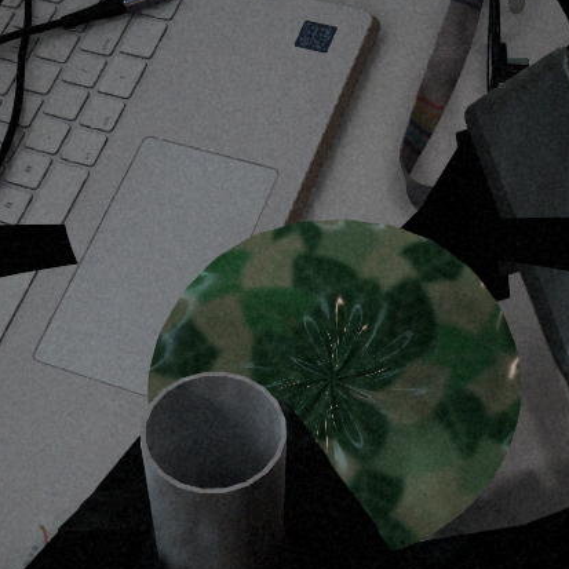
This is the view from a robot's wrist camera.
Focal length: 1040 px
Operator: What's the distance to the black eyeglasses located at (500, 61) from the camera position?
[A] 109.1 centimetres [B] 24.1 centimetres [C] 39.9 centimetres [D] 66.0 centimetres
Robot: [C]
Operator: Length of the straight line joining the black eyeglasses located at (500, 61) and the white tube located at (221, 447)?
[A] 19.7 centimetres [B] 56.8 centimetres [C] 33.4 centimetres
Robot: [C]
Operator: distance point (292, 92) and point (471, 130)
[A] 49.9 centimetres [B] 22.9 centimetres
Robot: [B]
Operator: How much depth separates the white tube located at (221, 447) from point (471, 130)?
[A] 6.8 centimetres [B] 13.7 centimetres [C] 27.7 centimetres
Robot: [B]
Operator: farther from camera: point (546, 90) than point (419, 175)?
[A] No [B] Yes
Robot: [A]
Operator: Tell me the distance from the camera to point (54, 42).
[A] 72.3 centimetres [B] 47.3 centimetres
Robot: [B]
Operator: Tell me the distance from the viewpoint to point (356, 321).
[A] 26.7 centimetres [B] 14.8 centimetres [C] 4.5 centimetres [D] 8.2 centimetres
Robot: [A]
Operator: In the actual world, point (356, 321) is how far from point (54, 42)?
[A] 13.2 centimetres [B] 26.7 centimetres
Robot: [B]
